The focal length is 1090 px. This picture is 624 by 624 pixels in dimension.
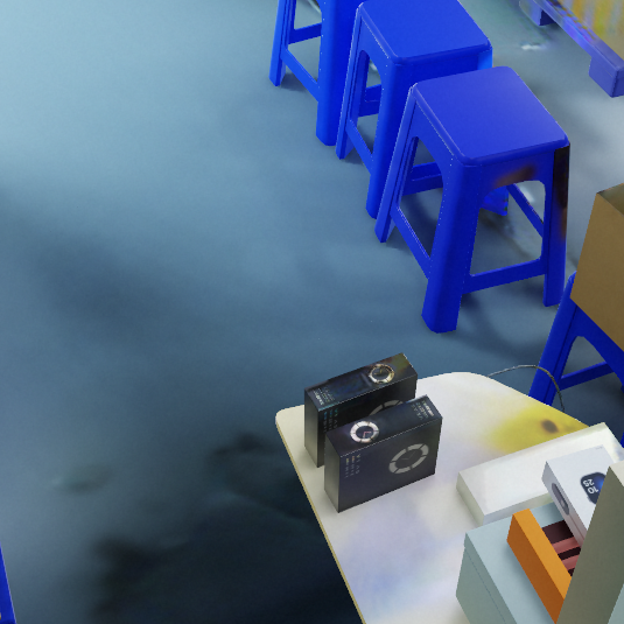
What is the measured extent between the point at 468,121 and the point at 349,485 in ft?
3.666

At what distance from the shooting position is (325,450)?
144.6 centimetres

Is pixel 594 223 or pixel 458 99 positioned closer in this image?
pixel 594 223

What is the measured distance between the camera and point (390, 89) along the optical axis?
2.547 m

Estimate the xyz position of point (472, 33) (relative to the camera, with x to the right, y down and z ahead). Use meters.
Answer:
(0.382, -0.661, 2.569)

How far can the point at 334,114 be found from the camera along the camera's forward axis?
9.672 feet

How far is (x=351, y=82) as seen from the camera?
2786 millimetres

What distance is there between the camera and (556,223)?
2.421m

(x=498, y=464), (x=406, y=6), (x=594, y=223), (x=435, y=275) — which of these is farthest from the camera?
(x=406, y=6)

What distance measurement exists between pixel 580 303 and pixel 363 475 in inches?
25.21

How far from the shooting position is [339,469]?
1.416 meters

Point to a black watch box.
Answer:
[379,451]

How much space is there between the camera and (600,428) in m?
1.542

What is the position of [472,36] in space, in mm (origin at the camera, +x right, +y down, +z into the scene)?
(380, -650, 2558)

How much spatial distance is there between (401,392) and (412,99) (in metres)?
1.091

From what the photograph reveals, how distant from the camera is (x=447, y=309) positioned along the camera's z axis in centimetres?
247.9

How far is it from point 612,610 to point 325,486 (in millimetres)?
576

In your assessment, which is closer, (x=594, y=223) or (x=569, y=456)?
(x=569, y=456)
